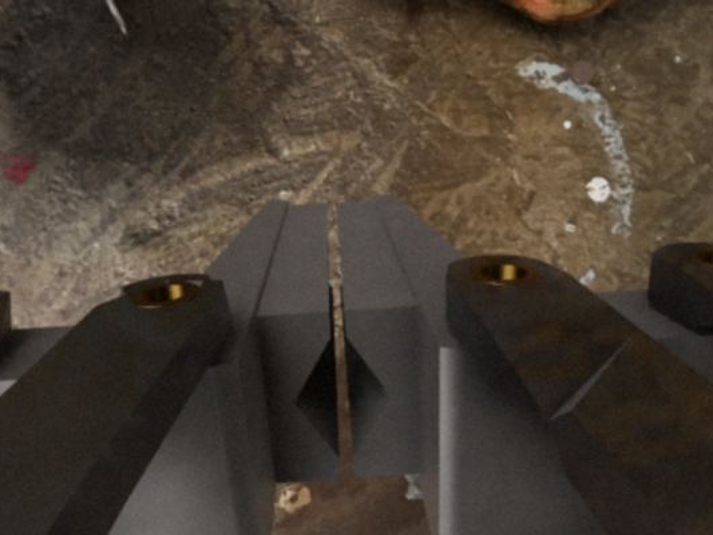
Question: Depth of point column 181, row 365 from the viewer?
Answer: ~37 millimetres

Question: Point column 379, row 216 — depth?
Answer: ~96 millimetres

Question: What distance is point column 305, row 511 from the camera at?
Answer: ~157 millimetres

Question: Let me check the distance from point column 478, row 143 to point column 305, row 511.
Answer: ~120 millimetres

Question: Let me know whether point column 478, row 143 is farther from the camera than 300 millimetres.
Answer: no

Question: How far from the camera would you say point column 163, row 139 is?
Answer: ~163 millimetres

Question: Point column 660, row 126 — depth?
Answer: ~170 millimetres

